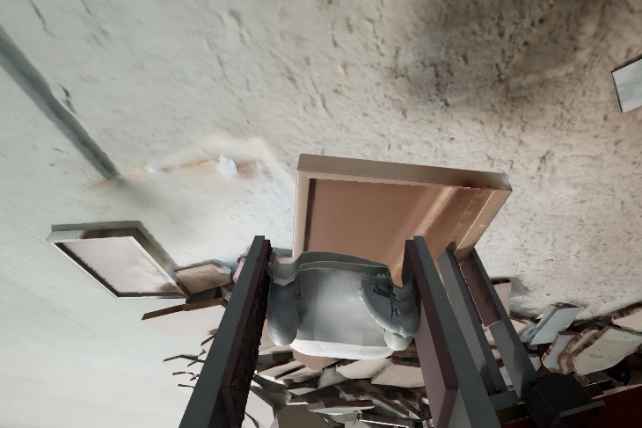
> pointing at the pale grey-green rectangular slab located at (638,80): required horizontal and vertical move
Report lengths in m. Format: JSON Positive means right and up.
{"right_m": 0.247, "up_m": 0.023}
> What's the remaining forward stroke to the pale grey-green rectangular slab located at (638,80)? Report lengths in m. Format: JSON
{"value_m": 0.189}
